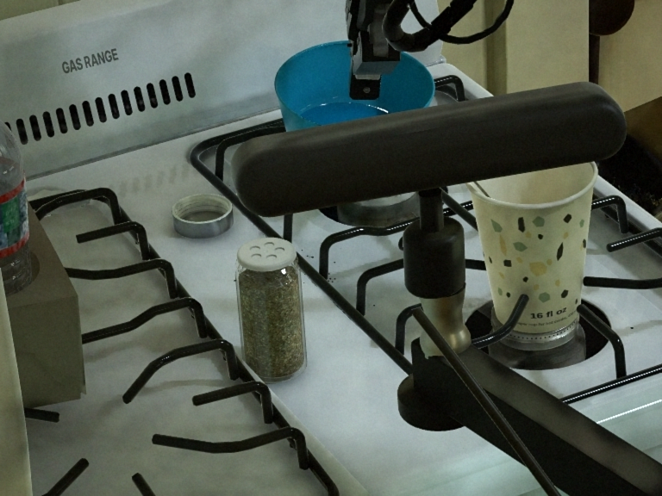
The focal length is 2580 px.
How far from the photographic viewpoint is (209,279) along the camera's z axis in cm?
183.4

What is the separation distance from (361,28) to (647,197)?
0.505m

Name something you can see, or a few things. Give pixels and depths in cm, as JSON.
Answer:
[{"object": "stove grate", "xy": [388, 231], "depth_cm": 183.8}, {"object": "metal jar lid", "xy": [194, 210], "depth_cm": 191.7}, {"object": "glass jar", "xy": [262, 334], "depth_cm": 169.0}]

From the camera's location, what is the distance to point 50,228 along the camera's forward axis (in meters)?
1.877

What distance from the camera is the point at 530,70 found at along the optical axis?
2271 mm

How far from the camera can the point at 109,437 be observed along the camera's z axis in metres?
1.639

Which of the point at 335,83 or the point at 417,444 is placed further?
the point at 335,83

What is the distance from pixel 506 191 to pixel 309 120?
0.182 metres

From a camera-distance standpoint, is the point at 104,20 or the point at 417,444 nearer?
the point at 417,444

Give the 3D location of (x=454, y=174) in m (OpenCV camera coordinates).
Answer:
(0.054, -0.032, 1.128)

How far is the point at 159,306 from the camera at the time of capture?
1703 millimetres

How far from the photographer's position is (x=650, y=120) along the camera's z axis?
2220 millimetres

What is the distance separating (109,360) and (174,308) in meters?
0.057

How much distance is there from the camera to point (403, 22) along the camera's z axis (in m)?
2.092

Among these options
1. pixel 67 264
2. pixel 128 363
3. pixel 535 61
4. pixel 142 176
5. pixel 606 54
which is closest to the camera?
pixel 128 363

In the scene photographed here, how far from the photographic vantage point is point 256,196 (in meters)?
1.120

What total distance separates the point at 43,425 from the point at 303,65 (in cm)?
43.0

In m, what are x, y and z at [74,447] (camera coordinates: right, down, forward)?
(-0.162, 0.126, 1.632)
